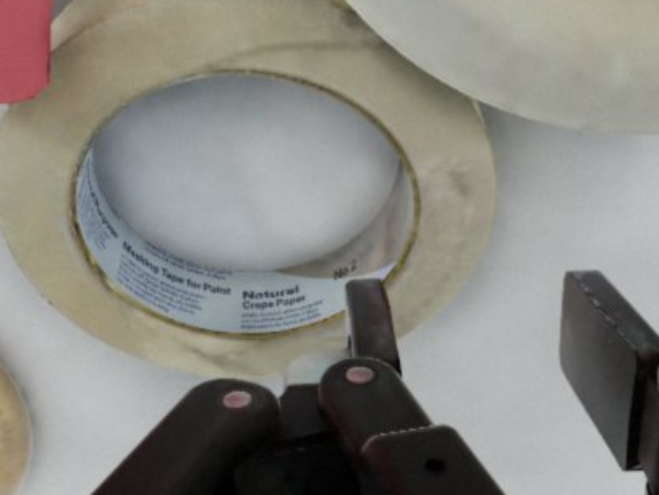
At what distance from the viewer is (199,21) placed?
162 millimetres

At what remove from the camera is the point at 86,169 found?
0.663 feet

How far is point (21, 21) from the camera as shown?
0.473 feet

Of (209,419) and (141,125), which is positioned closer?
(209,419)

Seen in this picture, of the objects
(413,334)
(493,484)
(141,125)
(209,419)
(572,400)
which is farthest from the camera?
(572,400)

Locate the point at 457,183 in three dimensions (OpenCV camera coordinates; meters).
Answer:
(0.029, -0.014, 0.192)

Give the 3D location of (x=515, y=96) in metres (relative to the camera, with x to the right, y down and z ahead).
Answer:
(0.035, -0.028, 0.160)

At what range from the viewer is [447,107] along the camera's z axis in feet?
0.586

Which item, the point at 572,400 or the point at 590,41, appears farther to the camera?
the point at 572,400

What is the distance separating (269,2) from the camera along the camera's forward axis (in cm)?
16.0

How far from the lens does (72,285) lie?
0.208 metres

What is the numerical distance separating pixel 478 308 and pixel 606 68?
0.108 meters

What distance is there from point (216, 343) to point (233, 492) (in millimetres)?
106

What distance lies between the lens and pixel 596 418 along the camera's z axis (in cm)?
15.7

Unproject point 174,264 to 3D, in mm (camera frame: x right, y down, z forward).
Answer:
(-43, 5, 232)

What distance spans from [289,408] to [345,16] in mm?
77

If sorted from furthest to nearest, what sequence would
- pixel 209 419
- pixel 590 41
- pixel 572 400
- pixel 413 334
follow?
pixel 572 400
pixel 413 334
pixel 590 41
pixel 209 419

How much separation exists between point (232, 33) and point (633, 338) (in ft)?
0.300

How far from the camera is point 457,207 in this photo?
0.646 feet

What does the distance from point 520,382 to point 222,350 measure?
0.104 metres

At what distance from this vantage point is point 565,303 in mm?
172

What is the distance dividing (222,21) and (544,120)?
0.065 m

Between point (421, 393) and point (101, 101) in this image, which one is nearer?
point (101, 101)
